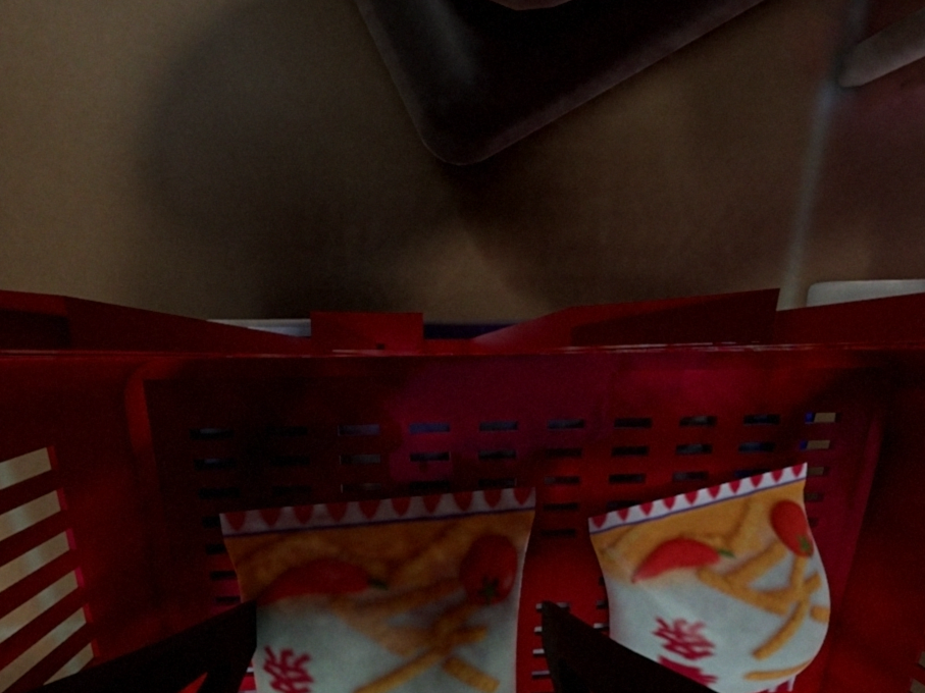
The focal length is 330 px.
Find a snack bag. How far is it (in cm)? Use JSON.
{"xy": [387, 665], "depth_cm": 9.8}
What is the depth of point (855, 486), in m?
0.135
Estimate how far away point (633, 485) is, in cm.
12.9
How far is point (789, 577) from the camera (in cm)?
11.2
